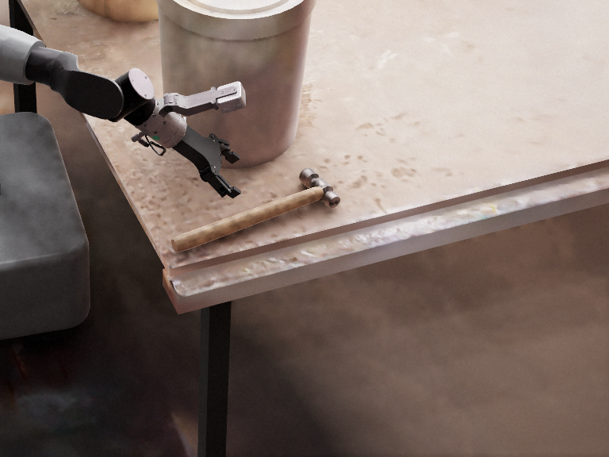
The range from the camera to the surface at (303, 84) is 3.9 metres.
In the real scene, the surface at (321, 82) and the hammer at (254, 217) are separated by 0.4 metres, point to point.
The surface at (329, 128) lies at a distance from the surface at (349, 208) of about 0.2 metres.
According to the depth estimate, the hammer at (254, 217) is 3.6 metres from the camera.
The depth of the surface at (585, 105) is 3.9 metres.
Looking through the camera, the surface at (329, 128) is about 3.8 metres away.
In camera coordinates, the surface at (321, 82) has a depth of 3.9 metres.
